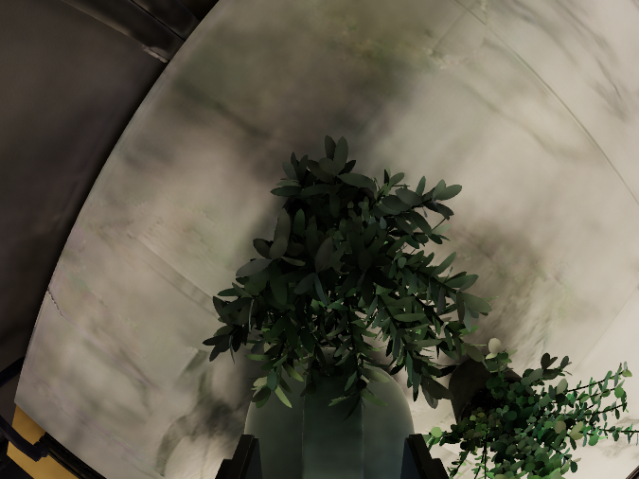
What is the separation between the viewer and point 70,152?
29.2cm

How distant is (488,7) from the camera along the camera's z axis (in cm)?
23.2

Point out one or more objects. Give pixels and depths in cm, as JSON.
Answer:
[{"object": "green bushy plant", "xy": [346, 256], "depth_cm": 12.7}, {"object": "green leafy plant", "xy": [483, 416], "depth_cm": 22.7}]

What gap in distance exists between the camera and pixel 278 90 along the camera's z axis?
25.1 centimetres

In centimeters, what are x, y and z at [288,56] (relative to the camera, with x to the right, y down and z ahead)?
(-2.3, -13.4, 24.6)

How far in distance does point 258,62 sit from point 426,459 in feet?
0.865

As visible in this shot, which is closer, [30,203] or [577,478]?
[30,203]

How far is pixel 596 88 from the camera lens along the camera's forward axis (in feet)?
0.788

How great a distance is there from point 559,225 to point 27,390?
58.1 centimetres

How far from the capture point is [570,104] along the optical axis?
245 mm

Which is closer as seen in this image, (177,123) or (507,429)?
(507,429)

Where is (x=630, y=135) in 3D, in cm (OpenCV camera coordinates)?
(28.8, -9.8, 24.6)

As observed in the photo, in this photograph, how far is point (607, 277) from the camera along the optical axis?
0.273 meters

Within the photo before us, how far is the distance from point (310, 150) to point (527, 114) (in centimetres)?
17.5

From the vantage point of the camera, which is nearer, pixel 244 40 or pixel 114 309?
pixel 244 40

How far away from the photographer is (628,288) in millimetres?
275

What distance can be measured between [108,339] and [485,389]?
0.326m

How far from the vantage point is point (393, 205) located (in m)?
0.137
